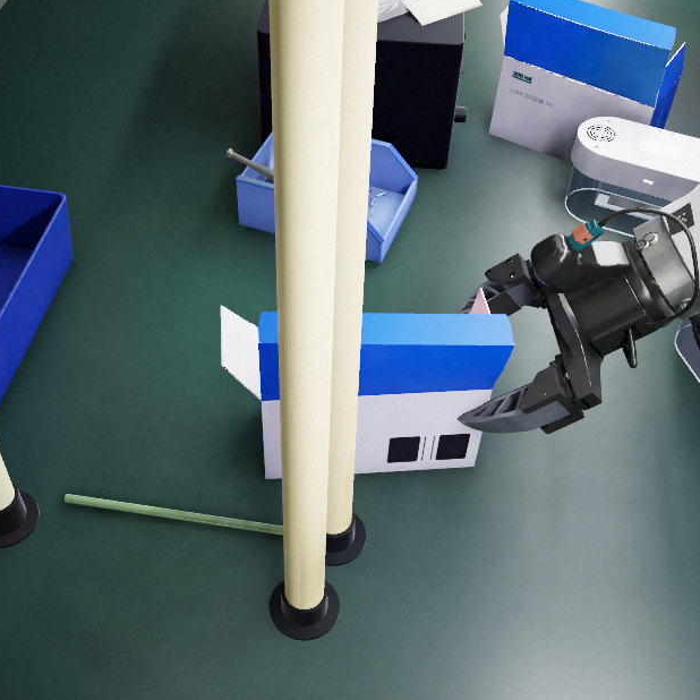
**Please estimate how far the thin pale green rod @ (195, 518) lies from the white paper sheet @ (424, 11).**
22.0 inches

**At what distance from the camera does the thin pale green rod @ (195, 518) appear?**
30.0 inches

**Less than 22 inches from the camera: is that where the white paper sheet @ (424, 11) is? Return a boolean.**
false

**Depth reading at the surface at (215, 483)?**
31.2 inches

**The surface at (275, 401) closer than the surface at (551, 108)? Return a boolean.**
true

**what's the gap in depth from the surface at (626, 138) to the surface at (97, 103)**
6.5 inches

